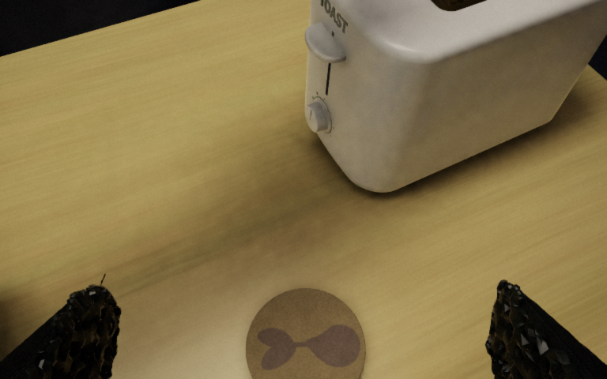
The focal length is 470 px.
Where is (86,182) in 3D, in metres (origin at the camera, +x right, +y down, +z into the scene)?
(-0.202, -0.006, 0.438)

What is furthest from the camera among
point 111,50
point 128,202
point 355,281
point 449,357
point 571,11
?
point 111,50

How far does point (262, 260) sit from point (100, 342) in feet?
0.95

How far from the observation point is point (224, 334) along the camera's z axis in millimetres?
363

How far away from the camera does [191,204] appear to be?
42.6 centimetres

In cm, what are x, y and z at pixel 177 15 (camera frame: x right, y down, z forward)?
(-15.3, -21.1, 56.8)

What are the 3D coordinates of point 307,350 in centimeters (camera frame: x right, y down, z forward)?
(0.3, 12.1, 35.1)

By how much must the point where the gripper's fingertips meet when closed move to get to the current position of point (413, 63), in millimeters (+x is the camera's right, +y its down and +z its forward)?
(70, -106, 181)

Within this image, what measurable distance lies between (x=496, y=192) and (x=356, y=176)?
134mm

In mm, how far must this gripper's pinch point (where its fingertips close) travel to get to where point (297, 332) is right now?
259

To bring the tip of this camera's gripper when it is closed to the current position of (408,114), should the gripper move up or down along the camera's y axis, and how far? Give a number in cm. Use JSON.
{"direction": "up", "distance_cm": 8.0}

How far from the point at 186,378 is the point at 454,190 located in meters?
0.28

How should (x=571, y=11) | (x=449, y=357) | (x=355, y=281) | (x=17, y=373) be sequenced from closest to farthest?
(x=17, y=373) < (x=571, y=11) < (x=449, y=357) < (x=355, y=281)

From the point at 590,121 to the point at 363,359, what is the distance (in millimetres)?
341

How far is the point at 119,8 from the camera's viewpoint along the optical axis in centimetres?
86.6

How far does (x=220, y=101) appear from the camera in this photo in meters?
0.49

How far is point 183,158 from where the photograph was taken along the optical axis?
453mm

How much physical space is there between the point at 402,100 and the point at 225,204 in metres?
0.19

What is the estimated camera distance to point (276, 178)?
1.447 ft

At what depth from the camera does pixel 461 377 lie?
0.35 metres

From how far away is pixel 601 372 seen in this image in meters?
0.08

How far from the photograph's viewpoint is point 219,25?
55.8cm

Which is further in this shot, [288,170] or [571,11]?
[288,170]

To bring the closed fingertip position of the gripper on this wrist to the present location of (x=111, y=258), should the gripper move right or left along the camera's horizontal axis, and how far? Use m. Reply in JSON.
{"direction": "left", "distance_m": 0.162}

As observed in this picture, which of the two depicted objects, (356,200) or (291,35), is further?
(291,35)

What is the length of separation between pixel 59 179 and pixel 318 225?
0.810ft

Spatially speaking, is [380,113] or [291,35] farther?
[291,35]
